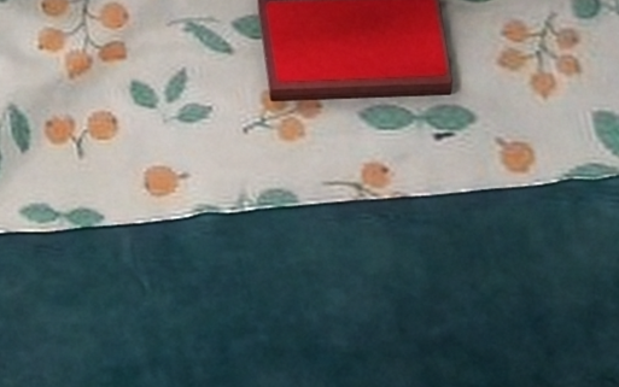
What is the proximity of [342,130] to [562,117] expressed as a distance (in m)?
0.154

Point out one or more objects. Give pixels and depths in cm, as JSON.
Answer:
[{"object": "red rectangular box", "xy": [344, 41], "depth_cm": 347.6}]

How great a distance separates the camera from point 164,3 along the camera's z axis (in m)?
3.511

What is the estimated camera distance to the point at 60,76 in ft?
11.399

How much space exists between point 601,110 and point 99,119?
0.348m

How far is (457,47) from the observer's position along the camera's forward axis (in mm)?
3494

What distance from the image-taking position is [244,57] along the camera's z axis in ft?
11.438

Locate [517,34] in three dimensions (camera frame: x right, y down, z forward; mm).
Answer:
(146, -112, 3501)

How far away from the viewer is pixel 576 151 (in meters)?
3.447

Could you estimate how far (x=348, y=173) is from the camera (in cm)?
343.3

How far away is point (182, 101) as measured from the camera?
11.366 feet

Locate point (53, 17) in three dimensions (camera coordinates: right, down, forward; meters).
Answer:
(-0.179, -0.123, 3.502)

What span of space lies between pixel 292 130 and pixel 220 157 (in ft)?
0.179

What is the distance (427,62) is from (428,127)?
4.7 centimetres

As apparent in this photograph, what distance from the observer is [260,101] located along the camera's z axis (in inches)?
136.43
